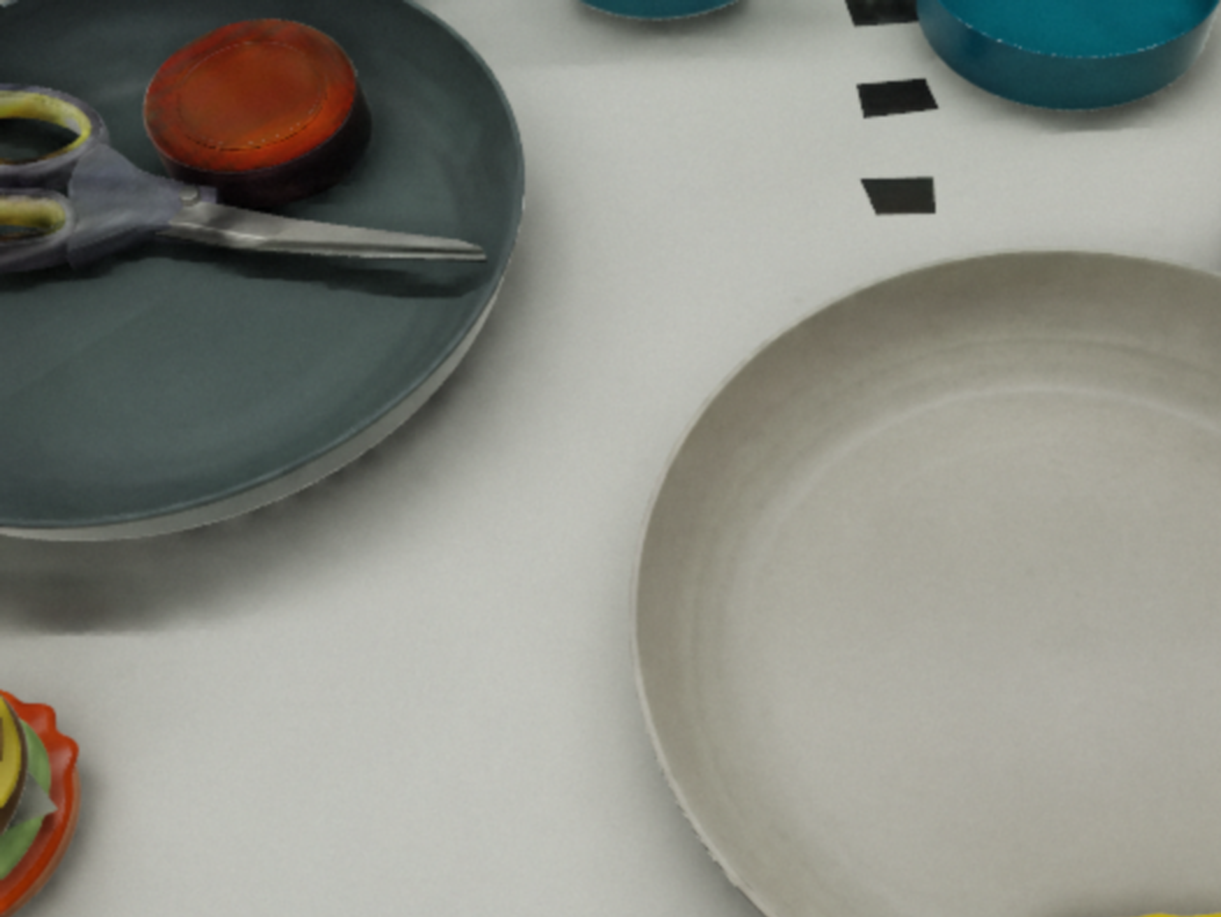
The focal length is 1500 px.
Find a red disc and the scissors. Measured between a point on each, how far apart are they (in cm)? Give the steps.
Red disc: pixel (270, 87), depth ≈ 52.9 cm
Scissors: pixel (84, 224), depth ≈ 51.0 cm
Gap in the image plane ≈ 7.8 cm
Depth gap = 52.9 − 51.0 = 1.9 cm
Straight-line distance = √(gap in the image plane² + depth gap²) = √(7.8² + 1.9²) = 8.0 cm
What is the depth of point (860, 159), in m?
0.543
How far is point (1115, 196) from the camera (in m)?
0.530
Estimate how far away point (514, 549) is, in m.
0.460
